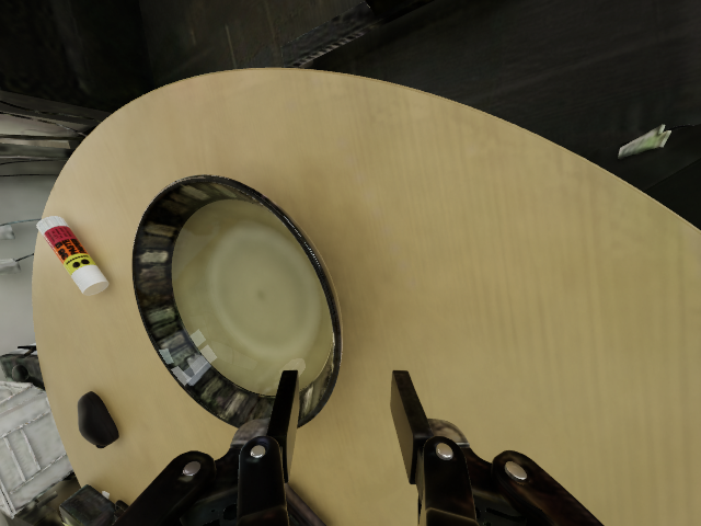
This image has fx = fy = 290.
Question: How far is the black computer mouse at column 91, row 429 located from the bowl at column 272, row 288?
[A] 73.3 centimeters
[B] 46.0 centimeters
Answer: B

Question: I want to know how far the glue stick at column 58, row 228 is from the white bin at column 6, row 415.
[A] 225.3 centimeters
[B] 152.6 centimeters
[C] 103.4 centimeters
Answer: C

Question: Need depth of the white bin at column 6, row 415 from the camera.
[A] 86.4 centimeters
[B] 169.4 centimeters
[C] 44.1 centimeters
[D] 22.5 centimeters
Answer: A

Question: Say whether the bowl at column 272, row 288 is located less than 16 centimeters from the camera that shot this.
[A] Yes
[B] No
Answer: B

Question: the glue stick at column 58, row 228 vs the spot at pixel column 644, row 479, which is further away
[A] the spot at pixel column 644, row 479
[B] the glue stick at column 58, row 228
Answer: B

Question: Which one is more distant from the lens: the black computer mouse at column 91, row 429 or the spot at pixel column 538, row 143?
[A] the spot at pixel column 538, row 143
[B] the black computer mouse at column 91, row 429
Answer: B

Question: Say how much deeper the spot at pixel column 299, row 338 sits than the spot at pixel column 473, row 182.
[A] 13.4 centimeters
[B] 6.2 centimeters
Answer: B

